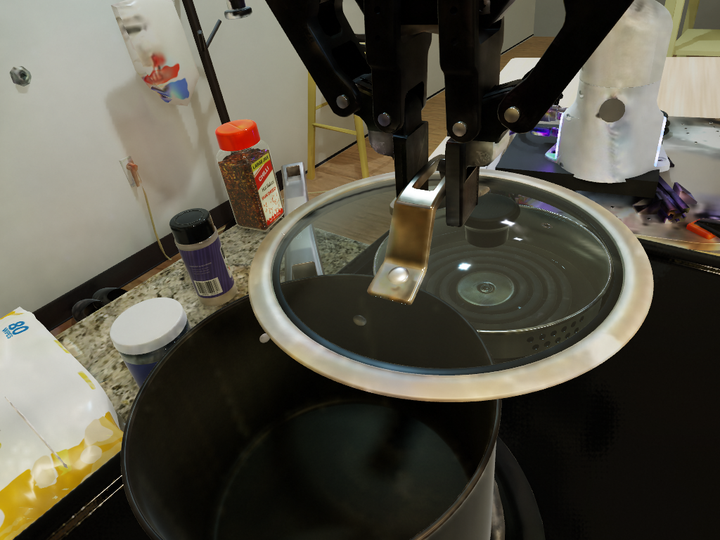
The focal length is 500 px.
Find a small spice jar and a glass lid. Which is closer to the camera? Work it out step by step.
Small spice jar: pixel (202, 259), depth ≈ 55.4 cm
Glass lid: pixel (403, 288), depth ≈ 19.4 cm
Depths: 19.4 < 55.4
Closer: glass lid
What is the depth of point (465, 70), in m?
0.165
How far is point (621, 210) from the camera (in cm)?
78.5
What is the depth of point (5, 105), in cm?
168.9
